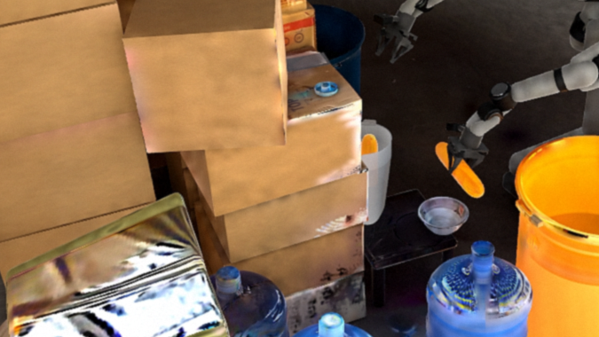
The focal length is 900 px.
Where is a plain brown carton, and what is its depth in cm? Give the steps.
Position in the image: (202, 65)
Edges: (128, 68), (285, 57)
Size in pixels = sqrt((285 - 128)^2 + (68 - 57)^2) = 157 px
Actual size ≈ 35.7 cm
Depth = focal length * actual size / size in pixels = 900 * 35.7 / 157 = 204.6 cm
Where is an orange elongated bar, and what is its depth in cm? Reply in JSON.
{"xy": [464, 177], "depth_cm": 248.9}
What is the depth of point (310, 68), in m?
2.365
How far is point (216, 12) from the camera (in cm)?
199.1
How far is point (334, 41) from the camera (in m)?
3.237
